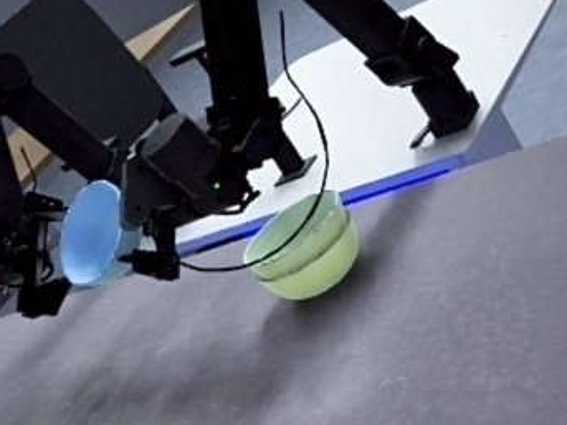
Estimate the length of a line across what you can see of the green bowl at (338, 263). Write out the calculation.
Actual size ≈ 11.6 cm
Edge pixels: (273, 292), (356, 233)
Size in the image = √((356 − 273)² + (292 − 233)²) = 102 px
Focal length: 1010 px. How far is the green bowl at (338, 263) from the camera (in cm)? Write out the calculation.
Distance from the camera = focal length × actual size ÷ size in the image = 1010 × 11.6 ÷ 102 = 114.9 cm
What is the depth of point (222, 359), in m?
1.201
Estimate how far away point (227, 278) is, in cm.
139.2
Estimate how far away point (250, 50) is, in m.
1.102
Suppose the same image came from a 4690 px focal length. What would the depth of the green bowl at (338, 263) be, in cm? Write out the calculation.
Distance from the camera = focal length × actual size ÷ size in the image = 4690 × 11.6 ÷ 102 = 533.4 cm
